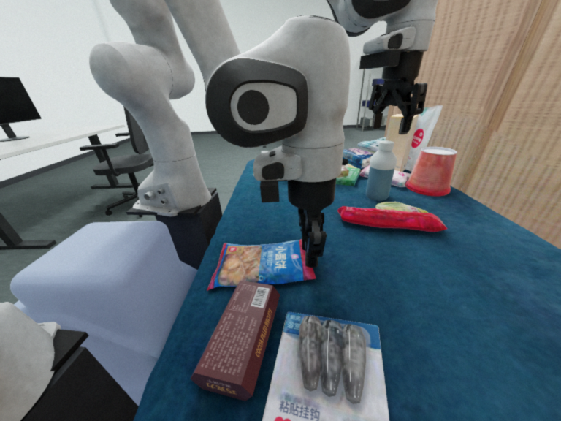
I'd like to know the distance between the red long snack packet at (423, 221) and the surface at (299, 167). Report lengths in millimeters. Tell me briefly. 349 mm
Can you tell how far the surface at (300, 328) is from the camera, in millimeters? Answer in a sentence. I'd estimate 292 mm.
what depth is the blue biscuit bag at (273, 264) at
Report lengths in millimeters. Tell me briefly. Depth: 396 mm.
